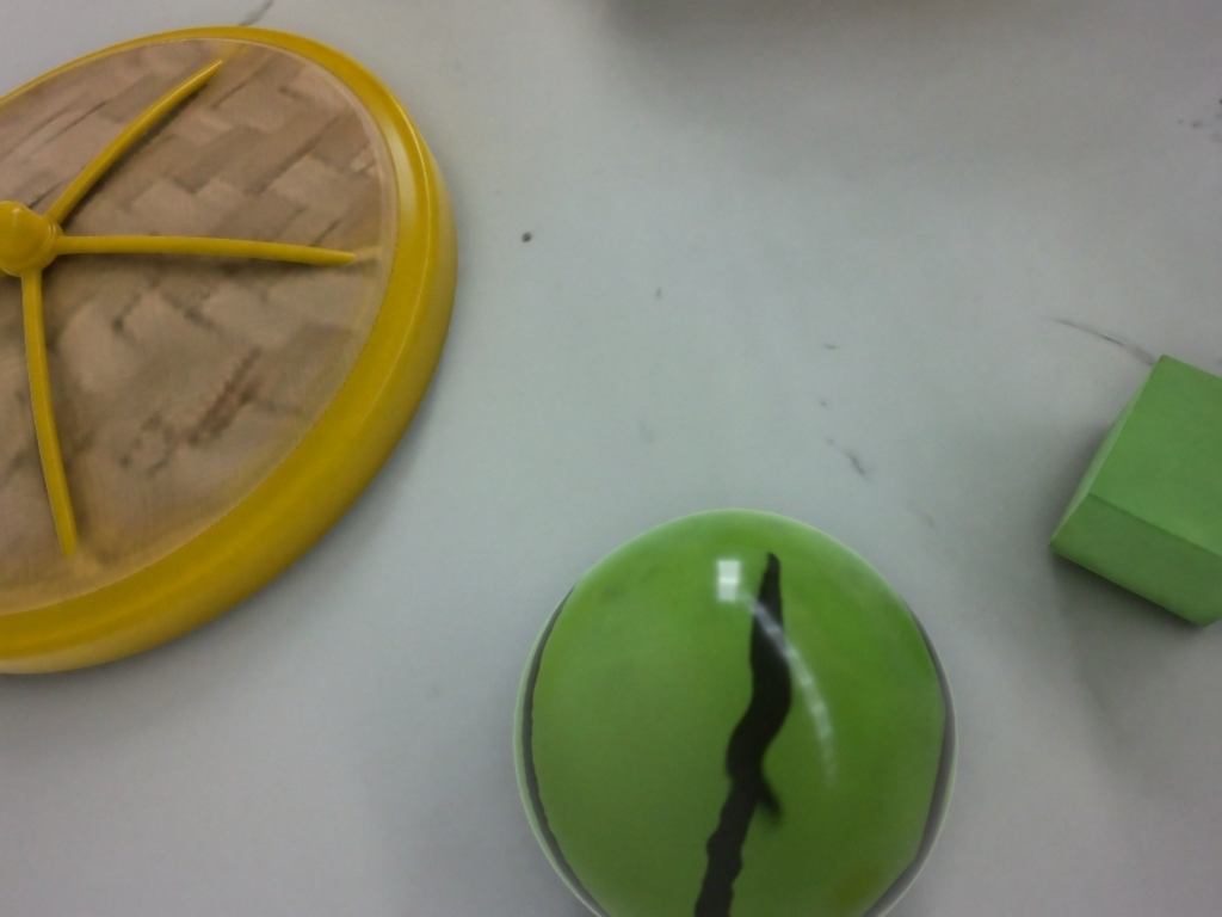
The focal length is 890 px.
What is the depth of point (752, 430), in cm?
22.5
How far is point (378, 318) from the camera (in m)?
0.238
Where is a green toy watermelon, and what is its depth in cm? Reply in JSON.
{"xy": [698, 687], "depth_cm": 12.7}
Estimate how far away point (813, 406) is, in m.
0.224
